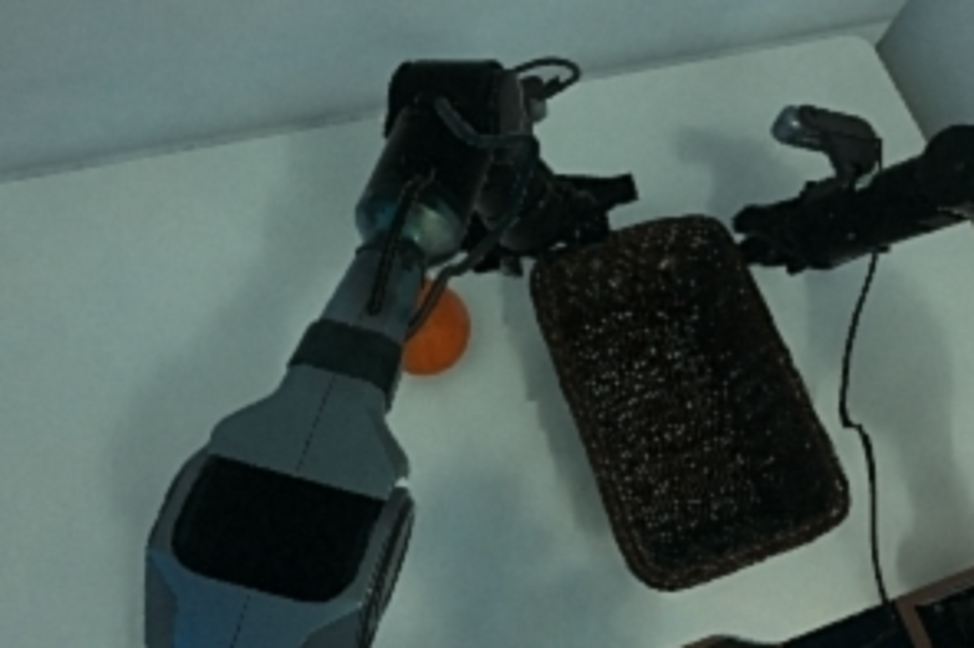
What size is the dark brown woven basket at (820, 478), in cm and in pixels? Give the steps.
Physical size ≈ 30.4 cm
Edge pixels: (625, 227), (752, 565)
Size in the image = √((752 - 625)² + (565 - 227)²) = 361 px
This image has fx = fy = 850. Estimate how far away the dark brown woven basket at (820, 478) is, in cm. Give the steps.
Depth = focal length · physical size / size in the image = 850 · 30.4 / 361 = 71.6 cm
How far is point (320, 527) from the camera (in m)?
0.35
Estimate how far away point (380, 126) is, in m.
0.88
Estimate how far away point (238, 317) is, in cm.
77.2
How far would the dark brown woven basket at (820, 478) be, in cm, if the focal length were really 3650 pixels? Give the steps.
Depth = focal length · physical size / size in the image = 3650 · 30.4 / 361 = 307.4 cm
